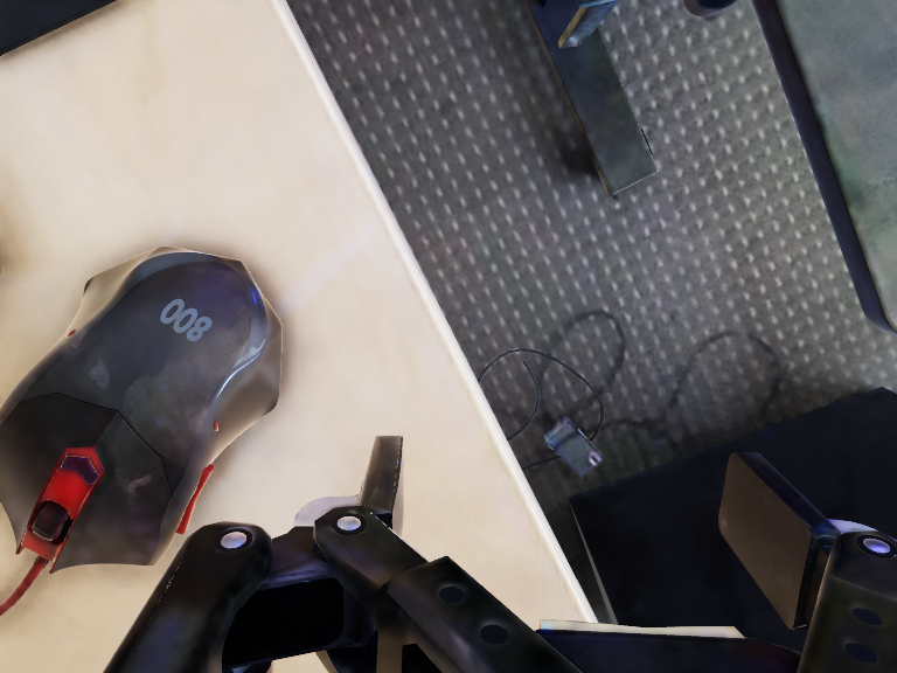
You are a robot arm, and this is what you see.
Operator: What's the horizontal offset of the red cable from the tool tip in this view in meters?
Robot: left 0.177 m
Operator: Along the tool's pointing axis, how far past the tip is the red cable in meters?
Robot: 0.043 m
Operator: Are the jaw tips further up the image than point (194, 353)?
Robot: no
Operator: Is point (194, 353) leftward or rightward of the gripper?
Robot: left
